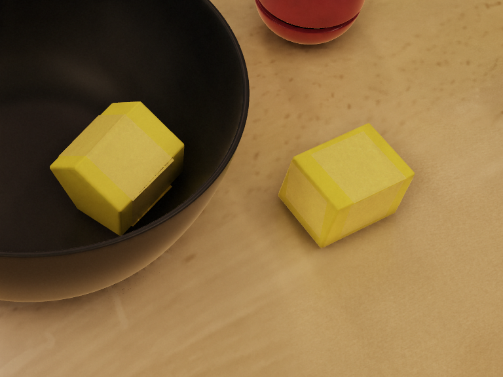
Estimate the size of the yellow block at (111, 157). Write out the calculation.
Real size ≈ 4.2 cm
Opposite edges: (83, 130), (157, 202)
Size in the image = √((157 − 83)² + (202 − 130)²) = 103 px
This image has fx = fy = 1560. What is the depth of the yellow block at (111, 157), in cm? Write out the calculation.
Distance from the camera = focal length × real size ÷ size in the image = 1560 × 4.2 ÷ 103 = 63.6 cm
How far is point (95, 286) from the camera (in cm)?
59.3
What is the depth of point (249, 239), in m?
0.647
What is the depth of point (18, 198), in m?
0.645
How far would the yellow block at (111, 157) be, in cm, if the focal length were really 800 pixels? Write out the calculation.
Distance from the camera = focal length × real size ÷ size in the image = 800 × 4.2 ÷ 103 = 32.6 cm
